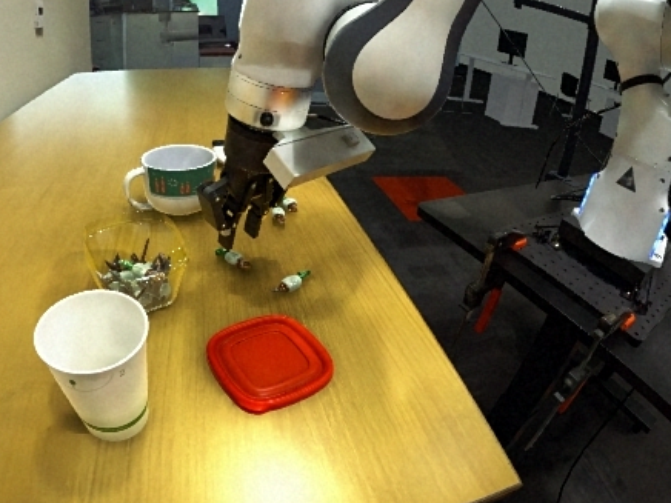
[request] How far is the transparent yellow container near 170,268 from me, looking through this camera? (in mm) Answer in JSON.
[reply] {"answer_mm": 402}
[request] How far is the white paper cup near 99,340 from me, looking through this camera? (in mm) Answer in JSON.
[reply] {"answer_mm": 310}
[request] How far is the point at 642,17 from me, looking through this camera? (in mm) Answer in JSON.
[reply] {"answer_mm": 414}
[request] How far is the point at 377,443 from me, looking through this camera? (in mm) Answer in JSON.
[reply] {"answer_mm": 344}
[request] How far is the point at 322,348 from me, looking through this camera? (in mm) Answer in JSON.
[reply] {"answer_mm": 421}
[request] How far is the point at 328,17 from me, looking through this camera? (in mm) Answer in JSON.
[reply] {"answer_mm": 337}
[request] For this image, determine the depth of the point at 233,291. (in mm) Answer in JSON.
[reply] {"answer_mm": 491}
